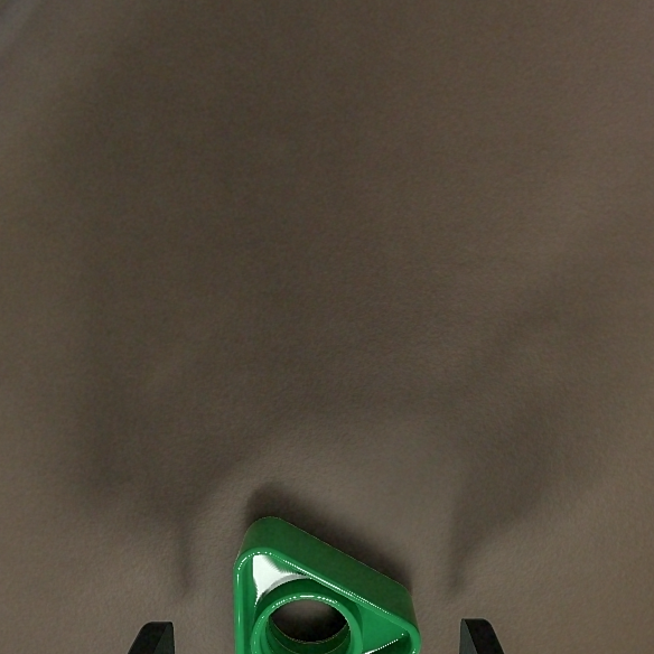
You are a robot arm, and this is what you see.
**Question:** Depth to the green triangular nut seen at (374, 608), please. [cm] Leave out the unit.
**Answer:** 10.5

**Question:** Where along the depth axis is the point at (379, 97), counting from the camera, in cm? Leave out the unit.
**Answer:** 10.6

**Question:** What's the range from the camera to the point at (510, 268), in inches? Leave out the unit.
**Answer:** 4.3

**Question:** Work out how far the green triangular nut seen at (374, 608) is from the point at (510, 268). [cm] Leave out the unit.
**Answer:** 9.0

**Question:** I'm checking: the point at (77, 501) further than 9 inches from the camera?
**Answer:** No

